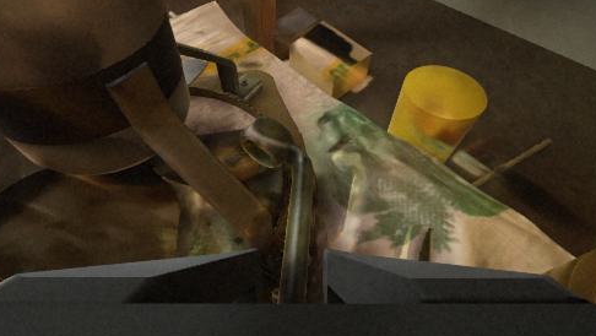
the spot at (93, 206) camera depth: 19.9 cm
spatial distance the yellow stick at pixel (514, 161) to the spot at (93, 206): 77.2 cm
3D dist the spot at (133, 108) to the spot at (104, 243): 9.9 cm
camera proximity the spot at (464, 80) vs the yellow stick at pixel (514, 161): the spot at (464, 80)
